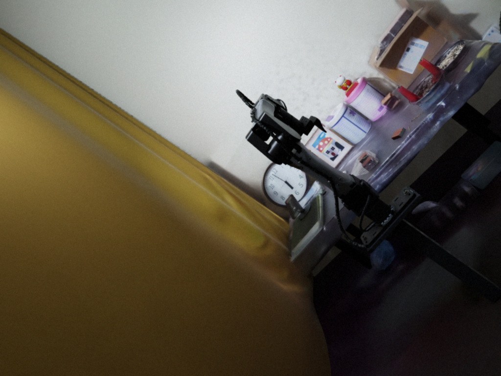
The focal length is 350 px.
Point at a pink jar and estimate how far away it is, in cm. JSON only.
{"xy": [368, 104], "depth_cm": 157.8}
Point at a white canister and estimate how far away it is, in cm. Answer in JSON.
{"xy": [353, 132], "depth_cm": 163.8}
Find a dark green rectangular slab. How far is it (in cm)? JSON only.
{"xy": [307, 231], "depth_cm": 147.4}
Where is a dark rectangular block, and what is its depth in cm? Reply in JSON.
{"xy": [292, 207], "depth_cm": 166.5}
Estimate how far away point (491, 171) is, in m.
1.33
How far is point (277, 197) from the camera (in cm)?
193.5
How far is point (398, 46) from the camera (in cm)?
145.8
